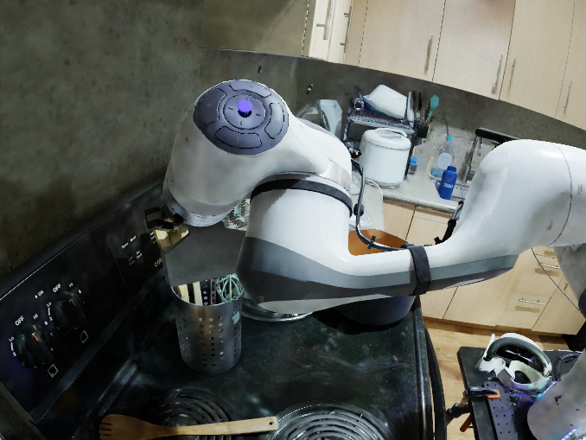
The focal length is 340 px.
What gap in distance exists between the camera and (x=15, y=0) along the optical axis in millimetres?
260

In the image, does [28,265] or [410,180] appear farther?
[410,180]

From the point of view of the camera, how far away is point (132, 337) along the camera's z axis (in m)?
0.56

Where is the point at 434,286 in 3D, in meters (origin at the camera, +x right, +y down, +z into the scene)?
(0.119, 0.057, 0.263)

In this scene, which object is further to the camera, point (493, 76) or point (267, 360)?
point (493, 76)

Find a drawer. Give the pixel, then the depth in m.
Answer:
(517, 297), 1.691 m

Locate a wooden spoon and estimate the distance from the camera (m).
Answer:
(121,430), 0.412 m

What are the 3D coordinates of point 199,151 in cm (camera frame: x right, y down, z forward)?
(-6.8, -4.9, 23.4)

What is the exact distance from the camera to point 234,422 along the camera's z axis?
47.1 cm

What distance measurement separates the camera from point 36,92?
0.36m

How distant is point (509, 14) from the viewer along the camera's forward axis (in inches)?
51.08

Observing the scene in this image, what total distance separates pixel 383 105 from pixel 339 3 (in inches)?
33.82

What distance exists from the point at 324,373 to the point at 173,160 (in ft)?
1.66

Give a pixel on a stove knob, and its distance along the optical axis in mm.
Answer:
[27,341], 286 mm

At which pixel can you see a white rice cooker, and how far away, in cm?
[381, 160], 161.7 cm

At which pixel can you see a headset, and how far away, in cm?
(533, 357), 72.4 cm

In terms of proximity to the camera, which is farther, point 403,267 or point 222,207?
point 222,207

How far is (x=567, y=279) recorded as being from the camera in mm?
319

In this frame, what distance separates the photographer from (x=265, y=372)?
592 millimetres

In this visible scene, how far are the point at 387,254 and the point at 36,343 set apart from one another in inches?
15.31

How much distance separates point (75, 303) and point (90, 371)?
0.539ft

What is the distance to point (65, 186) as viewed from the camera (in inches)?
18.41
